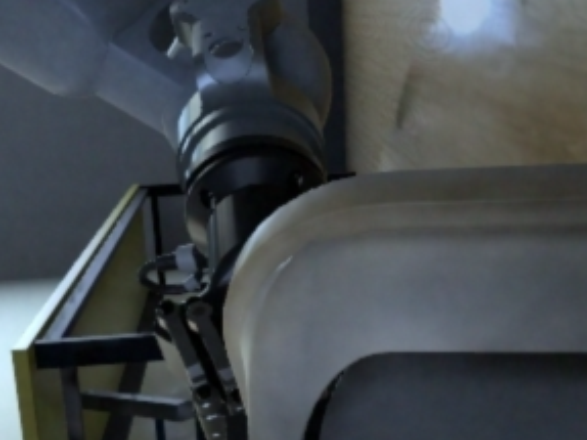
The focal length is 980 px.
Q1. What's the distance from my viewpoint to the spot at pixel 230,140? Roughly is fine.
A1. 44 cm

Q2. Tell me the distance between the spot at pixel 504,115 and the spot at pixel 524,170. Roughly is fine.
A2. 132 cm

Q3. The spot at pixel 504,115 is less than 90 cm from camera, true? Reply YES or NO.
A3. NO

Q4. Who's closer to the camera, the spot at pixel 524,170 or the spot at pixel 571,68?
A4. the spot at pixel 524,170

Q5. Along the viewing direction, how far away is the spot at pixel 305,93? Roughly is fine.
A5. 52 cm

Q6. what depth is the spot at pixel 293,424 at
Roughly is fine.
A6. 24 cm

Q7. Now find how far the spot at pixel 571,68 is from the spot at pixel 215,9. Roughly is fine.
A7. 82 cm

